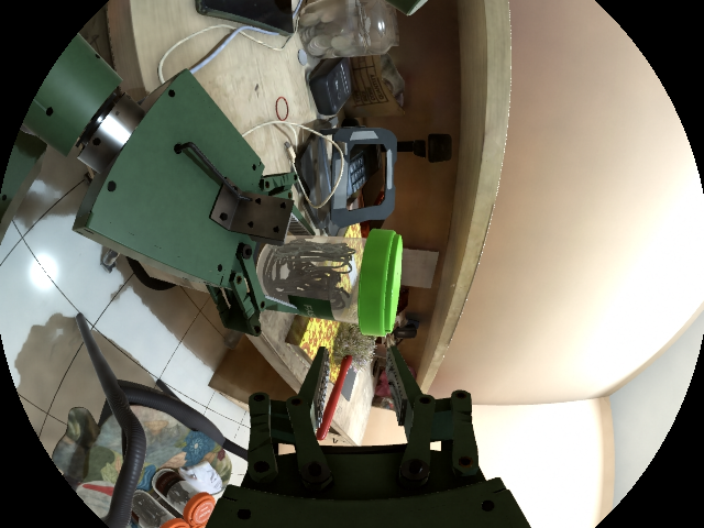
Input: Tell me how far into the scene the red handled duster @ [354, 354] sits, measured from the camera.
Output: 432 millimetres
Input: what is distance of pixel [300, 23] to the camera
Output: 231 millimetres
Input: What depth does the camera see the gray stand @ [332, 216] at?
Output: 363 millimetres
